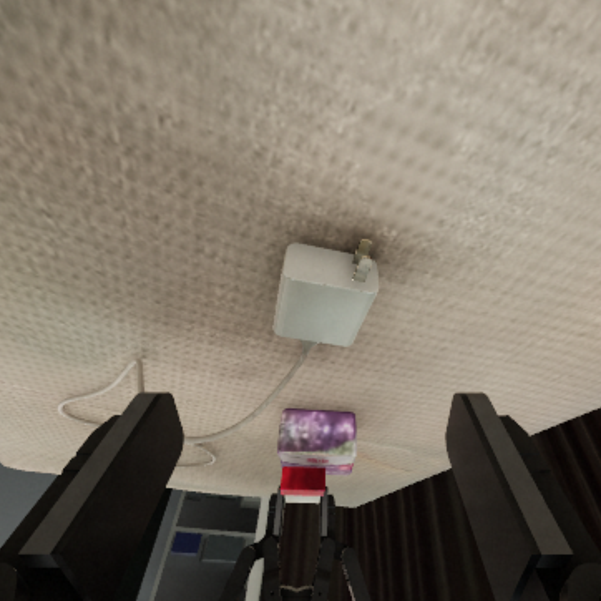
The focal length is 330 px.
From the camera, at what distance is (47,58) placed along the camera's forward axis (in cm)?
12.9

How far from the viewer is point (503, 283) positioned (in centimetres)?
18.5

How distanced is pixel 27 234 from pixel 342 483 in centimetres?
54.1

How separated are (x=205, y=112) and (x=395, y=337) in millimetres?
180

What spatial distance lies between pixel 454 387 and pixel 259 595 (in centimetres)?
97.5

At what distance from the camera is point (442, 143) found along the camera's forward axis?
5.12 inches

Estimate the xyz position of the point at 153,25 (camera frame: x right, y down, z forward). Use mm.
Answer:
(-48, -94, 116)

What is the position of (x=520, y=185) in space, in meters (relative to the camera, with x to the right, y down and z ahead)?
(0.101, -0.053, 0.138)

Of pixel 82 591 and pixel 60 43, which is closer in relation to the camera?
pixel 82 591

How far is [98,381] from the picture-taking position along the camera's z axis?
336 millimetres

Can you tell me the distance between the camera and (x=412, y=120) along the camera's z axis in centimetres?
12.5

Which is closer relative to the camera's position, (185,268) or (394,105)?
(394,105)

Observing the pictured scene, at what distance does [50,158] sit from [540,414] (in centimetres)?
41.8

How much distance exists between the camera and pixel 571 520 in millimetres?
57

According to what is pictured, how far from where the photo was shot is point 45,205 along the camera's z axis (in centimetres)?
18.2

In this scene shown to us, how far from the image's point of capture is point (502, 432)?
69 mm

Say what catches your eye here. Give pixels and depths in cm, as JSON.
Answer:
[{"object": "white charger plug", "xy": [324, 309], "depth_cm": 17.7}, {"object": "thin cable", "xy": [276, 390], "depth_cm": 24.4}]
